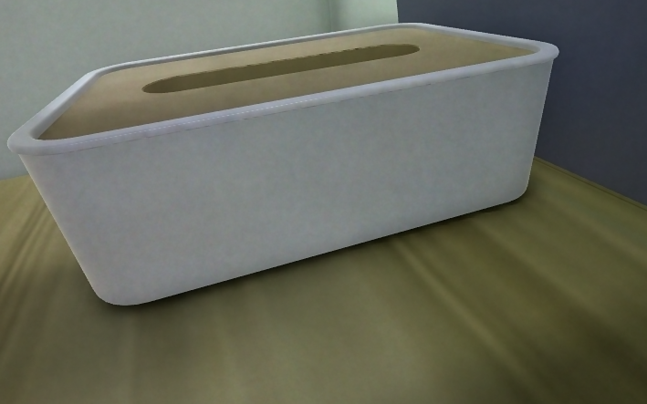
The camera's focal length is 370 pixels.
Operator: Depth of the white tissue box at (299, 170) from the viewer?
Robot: The depth is 4.6 in.
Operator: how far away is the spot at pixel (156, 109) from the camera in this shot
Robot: 4.7 in.
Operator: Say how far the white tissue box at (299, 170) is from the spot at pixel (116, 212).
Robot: It's about 2.1 in.
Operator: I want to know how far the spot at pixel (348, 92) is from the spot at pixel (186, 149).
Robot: Roughly 1.9 in in a straight line.
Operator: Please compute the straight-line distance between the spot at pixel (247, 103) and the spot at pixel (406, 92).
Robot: Around 2.0 in, point to point.
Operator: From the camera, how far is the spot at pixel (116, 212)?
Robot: Its depth is about 4.1 in.
